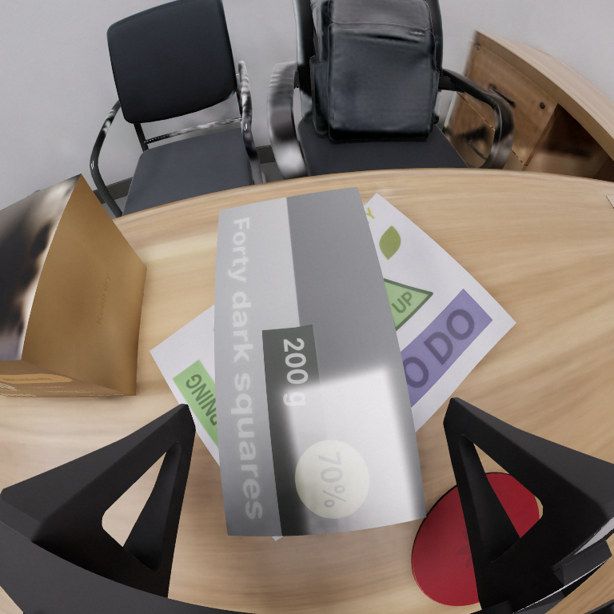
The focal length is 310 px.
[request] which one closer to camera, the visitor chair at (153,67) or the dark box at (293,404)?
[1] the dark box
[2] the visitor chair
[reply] 1
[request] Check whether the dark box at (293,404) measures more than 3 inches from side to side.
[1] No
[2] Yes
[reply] 1
